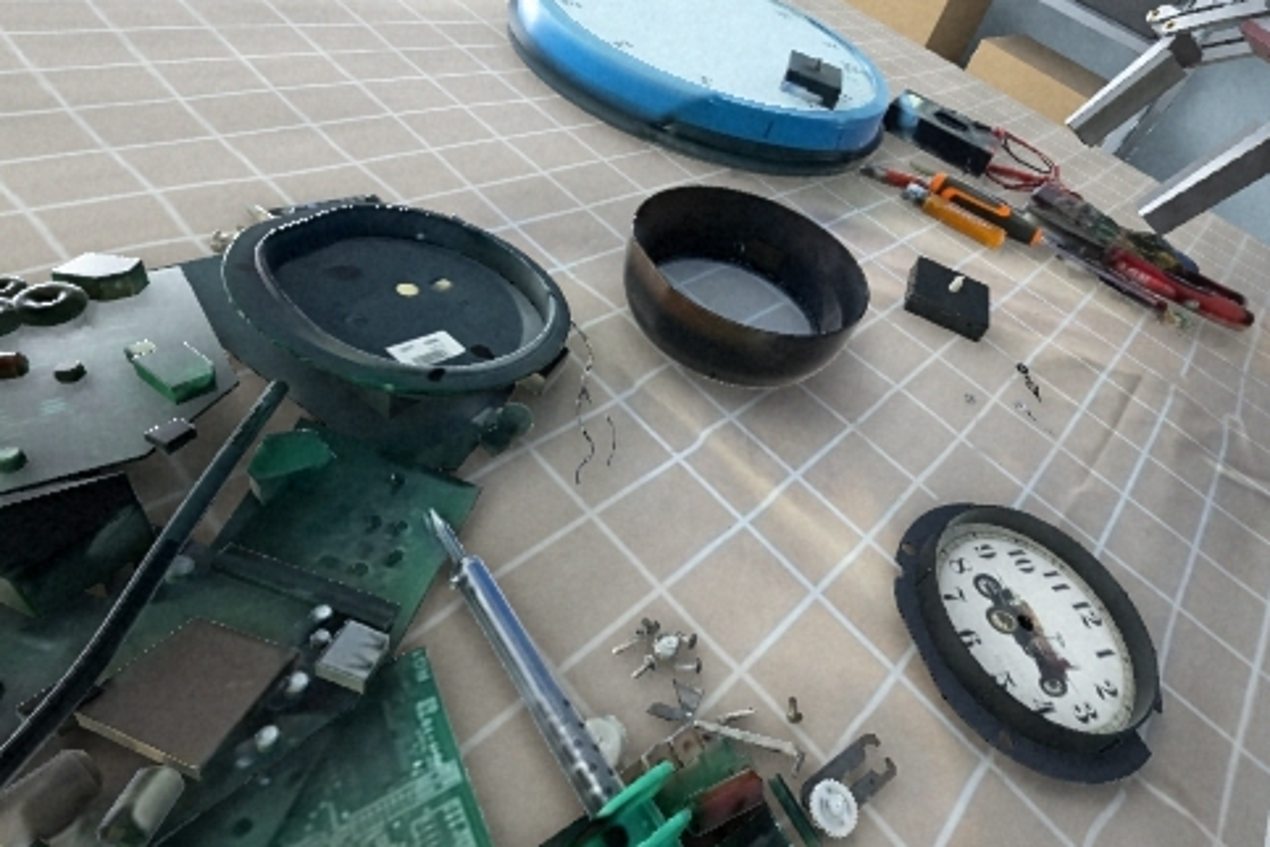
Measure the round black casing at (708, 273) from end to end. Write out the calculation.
Actual size ≈ 12.3 cm
Edges: (628, 233), (846, 342)
Apparent size = sqrt((846 - 628)^2 + (342 - 233)^2) = 244 px
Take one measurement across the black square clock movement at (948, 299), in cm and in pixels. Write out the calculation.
Actual size ≈ 6.0 cm
Edges: (907, 280), (990, 318)
Apparent size = sqrt((990 - 907)^2 + (318 - 280)^2) = 91 px
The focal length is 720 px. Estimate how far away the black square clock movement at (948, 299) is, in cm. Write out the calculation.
Depth = focal length * actual size / apparent size = 720 * 6.0 / 91 = 47.5 cm
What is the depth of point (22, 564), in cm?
18.9
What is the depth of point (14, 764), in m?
0.17
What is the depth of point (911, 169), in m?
0.67
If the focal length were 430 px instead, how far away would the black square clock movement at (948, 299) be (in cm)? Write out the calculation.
Depth = focal length * actual size / apparent size = 430 * 6.0 / 91 = 28.4 cm
